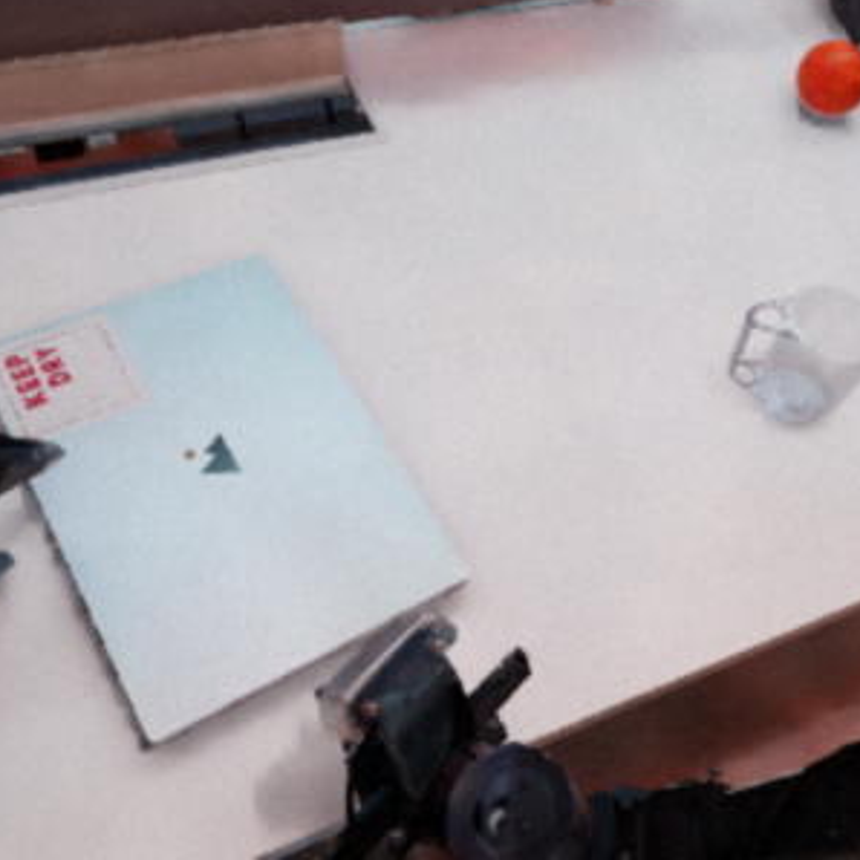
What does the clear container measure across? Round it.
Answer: About 11 centimeters across.
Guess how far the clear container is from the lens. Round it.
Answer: About 87 centimeters.
